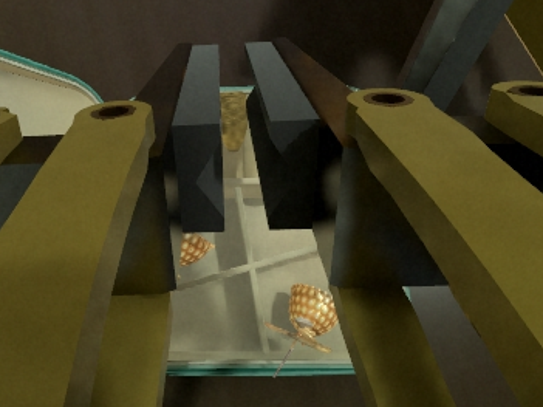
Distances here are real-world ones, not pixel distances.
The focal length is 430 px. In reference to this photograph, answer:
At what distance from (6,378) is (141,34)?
0.622ft

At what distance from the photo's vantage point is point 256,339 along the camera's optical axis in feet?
0.513

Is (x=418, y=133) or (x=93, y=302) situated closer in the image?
(x=93, y=302)

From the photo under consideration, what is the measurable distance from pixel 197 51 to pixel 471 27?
0.234 feet

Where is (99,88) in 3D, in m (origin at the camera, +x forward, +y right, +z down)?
(0.175, -0.075, -0.050)

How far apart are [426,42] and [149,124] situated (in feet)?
0.307

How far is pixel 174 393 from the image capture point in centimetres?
15.4

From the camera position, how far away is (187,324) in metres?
0.155

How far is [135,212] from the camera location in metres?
0.055

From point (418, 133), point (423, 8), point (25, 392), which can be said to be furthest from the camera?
point (423, 8)

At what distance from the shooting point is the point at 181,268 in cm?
15.8

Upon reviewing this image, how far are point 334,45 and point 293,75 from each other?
11.3cm

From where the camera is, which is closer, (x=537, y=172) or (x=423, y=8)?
(x=537, y=172)

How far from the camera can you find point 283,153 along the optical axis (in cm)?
6.9

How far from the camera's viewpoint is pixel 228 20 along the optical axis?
188 millimetres

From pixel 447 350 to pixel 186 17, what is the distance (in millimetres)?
170

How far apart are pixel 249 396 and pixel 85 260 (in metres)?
0.146

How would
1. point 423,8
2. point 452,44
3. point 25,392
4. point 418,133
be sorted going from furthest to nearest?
point 423,8 → point 452,44 → point 418,133 → point 25,392

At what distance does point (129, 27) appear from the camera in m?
0.183

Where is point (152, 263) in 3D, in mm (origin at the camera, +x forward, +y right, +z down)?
(59, -17, 9)

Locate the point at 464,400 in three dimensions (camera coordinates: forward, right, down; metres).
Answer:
(0.165, 0.066, 0.068)

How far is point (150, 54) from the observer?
181 mm

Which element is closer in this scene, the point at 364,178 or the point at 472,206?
the point at 472,206
